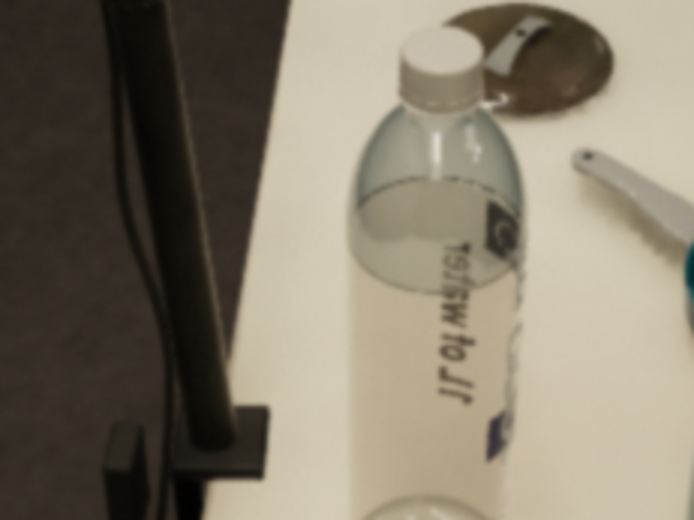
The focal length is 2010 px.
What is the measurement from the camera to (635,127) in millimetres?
1189

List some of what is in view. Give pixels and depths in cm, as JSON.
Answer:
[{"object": "clear water bottle", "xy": [410, 329], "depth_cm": 79.3}]

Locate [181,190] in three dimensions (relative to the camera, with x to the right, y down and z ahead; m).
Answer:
(-0.072, -0.030, 0.880)

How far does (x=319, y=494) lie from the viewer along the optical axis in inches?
38.39

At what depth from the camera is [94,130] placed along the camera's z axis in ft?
7.979

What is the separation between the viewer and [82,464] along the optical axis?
79.81 inches

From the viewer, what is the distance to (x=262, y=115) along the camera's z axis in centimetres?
245.3

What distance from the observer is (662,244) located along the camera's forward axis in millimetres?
1110

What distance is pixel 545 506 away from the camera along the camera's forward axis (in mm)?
968

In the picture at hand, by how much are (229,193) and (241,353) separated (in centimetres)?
130.2

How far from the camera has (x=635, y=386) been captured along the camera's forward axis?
102.8cm

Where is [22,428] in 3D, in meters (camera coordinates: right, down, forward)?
(-0.329, 0.171, 2.065)
